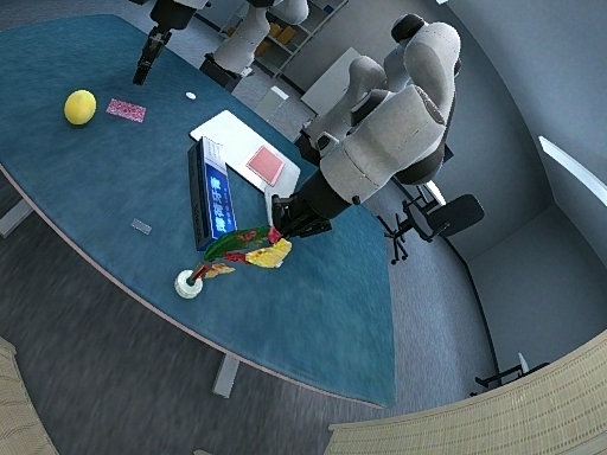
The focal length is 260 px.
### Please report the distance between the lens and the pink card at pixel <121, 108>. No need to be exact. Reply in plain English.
Somewhere near 42 cm.

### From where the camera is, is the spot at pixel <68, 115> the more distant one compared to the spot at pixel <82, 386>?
no

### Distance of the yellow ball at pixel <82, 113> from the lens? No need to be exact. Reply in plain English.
Roughly 30 cm.

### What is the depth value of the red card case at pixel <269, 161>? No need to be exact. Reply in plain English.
About 66 cm from the camera.

